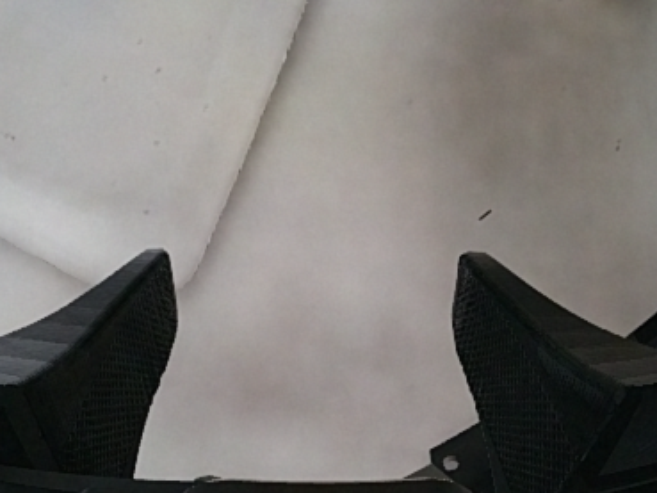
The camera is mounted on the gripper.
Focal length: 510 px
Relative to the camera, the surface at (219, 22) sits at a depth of 7.4 inches.
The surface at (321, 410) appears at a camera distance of 11.1 inches.
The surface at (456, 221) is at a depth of 9.1 inches.
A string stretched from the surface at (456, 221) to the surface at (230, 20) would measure 5.2 inches.
